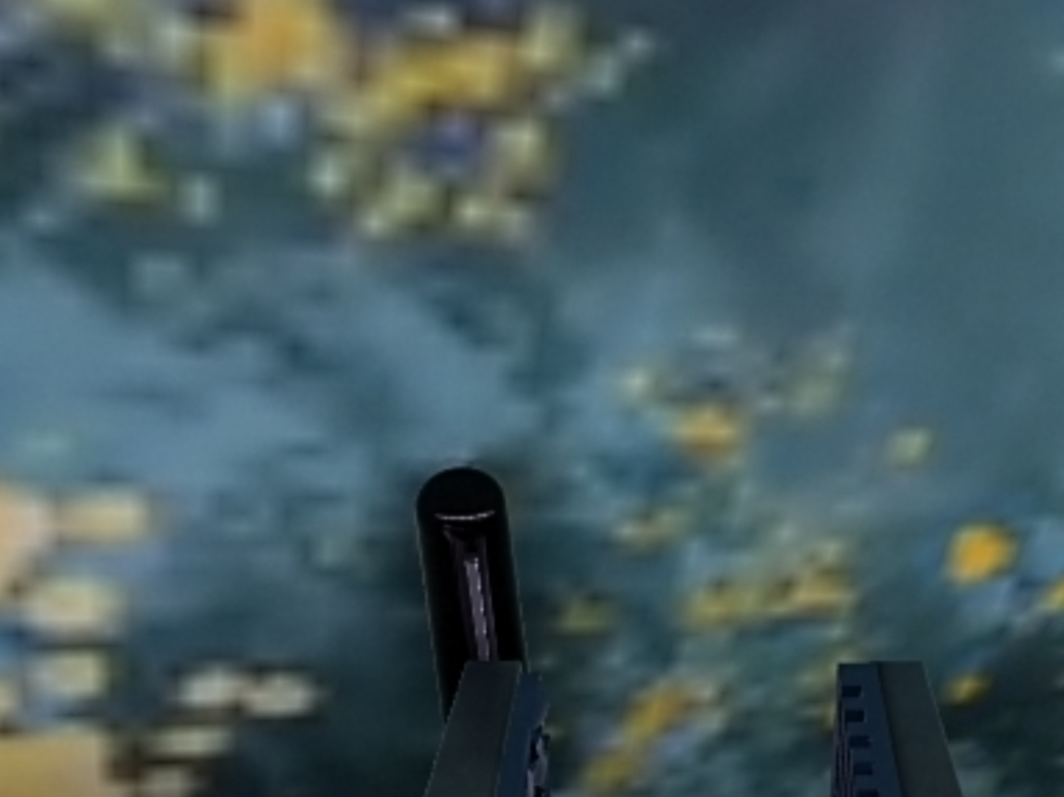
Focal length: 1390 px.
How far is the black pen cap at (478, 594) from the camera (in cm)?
16.3
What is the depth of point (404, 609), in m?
0.17
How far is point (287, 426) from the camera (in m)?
0.15
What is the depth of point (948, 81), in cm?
14.7
